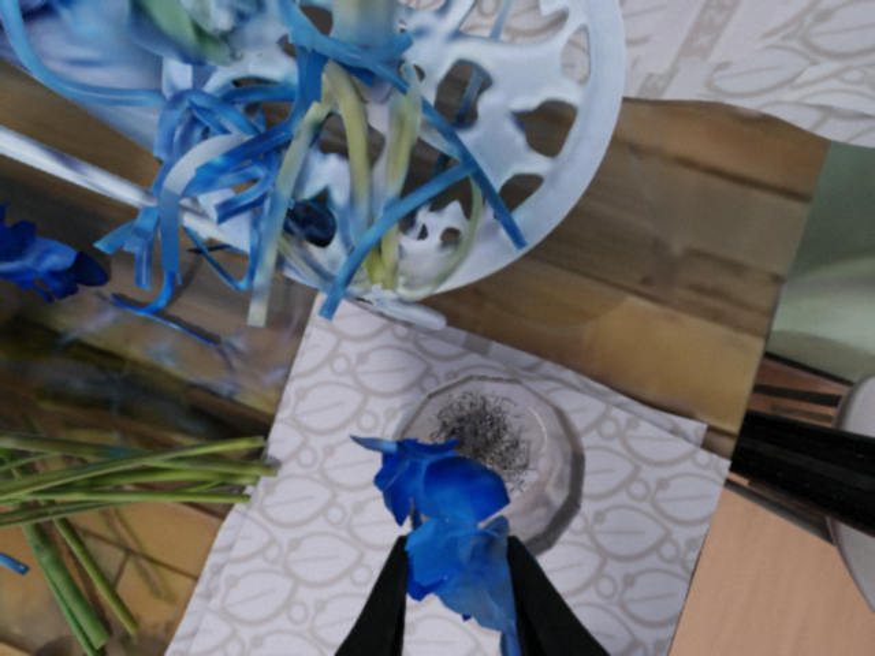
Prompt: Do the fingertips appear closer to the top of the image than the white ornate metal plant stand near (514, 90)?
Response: No.

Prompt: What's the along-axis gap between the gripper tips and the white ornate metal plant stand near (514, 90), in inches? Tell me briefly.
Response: The white ornate metal plant stand near (514, 90): 2.5 inches.

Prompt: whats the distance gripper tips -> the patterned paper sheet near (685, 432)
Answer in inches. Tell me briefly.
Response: Around 6.7 inches to the patterned paper sheet near (685, 432).

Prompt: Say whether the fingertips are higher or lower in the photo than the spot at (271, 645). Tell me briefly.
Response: The fingertips are higher in the photo.

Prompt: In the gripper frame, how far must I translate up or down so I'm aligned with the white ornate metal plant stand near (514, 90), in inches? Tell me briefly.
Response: Nudge it 6.9 inches up.

